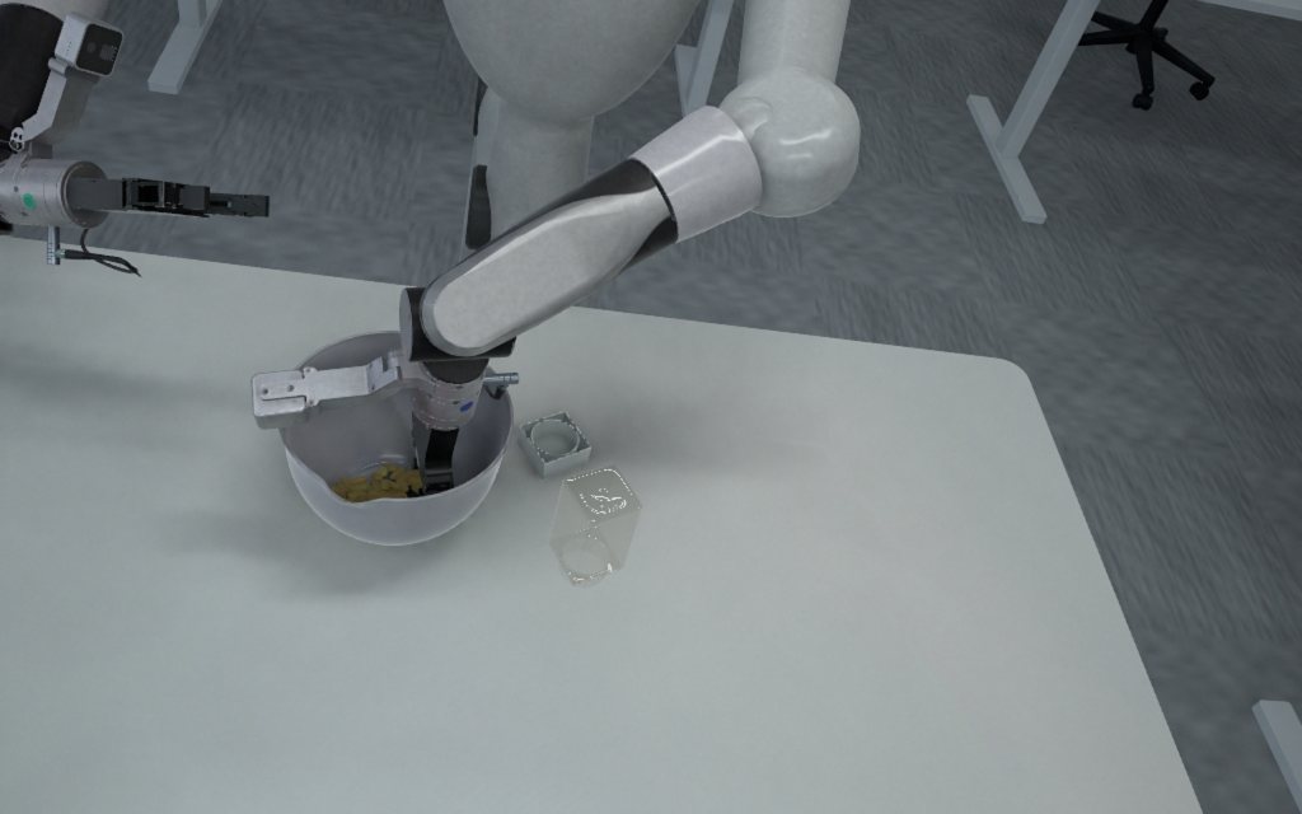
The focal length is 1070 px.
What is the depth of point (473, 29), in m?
1.051
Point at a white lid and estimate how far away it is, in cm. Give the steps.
Position in the image: (560, 447)
Endpoints: (525, 454), (582, 434)
Size in the image = sqrt((582 - 525)^2 + (454 - 434)^2) = 60 px
Real size ≈ 6.4 cm
Distance from the camera = focal length * real size / size in the image = 1070 * 6.4 / 60 = 114.1 cm
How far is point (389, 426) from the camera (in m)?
1.080
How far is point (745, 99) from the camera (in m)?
0.893
